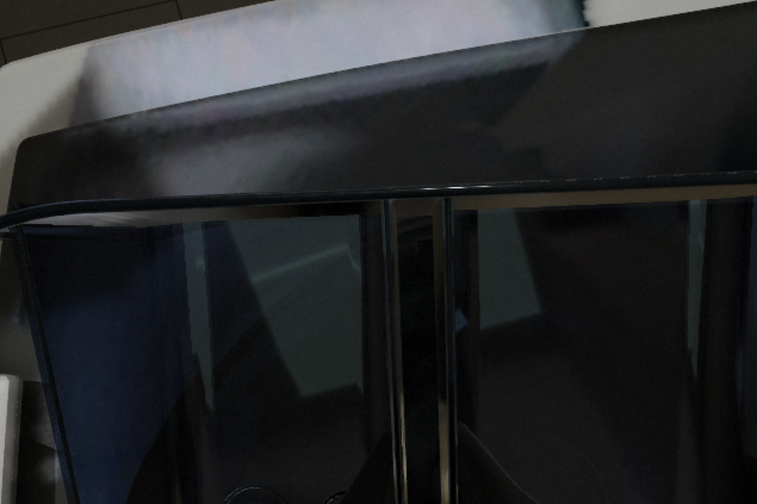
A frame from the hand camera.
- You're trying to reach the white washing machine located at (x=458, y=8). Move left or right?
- Right.
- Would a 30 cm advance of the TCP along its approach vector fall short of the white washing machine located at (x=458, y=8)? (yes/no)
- No.
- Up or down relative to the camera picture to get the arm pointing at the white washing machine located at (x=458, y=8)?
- Up.
